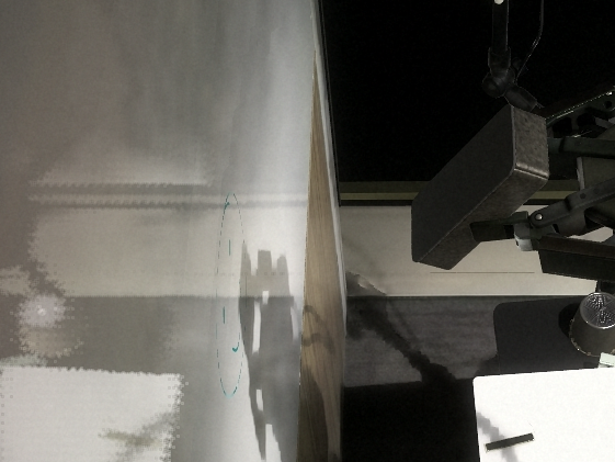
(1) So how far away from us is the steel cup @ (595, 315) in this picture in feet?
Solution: Seen from the camera, the steel cup @ (595, 315) lies at a depth of 5.5 feet.
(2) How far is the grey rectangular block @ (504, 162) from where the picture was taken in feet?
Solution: Measured from the camera, the grey rectangular block @ (504, 162) is 2.6 feet away.
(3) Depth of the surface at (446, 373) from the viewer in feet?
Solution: The z-distance from the camera to the surface at (446, 373) is 8.3 feet.
